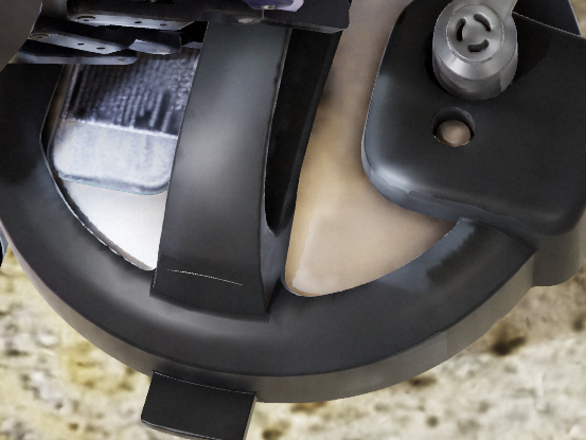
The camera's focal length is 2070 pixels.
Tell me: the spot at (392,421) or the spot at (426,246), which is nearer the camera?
The spot at (426,246) is nearer the lens.
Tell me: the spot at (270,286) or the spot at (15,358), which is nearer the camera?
The spot at (270,286) is nearer the lens.
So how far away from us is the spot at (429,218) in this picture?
Maybe 72.4cm.
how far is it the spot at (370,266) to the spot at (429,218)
approx 2.7cm
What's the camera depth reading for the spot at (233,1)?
The depth is 66.2cm.
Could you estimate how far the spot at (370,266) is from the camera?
The camera is 71.9cm from the spot at (370,266).
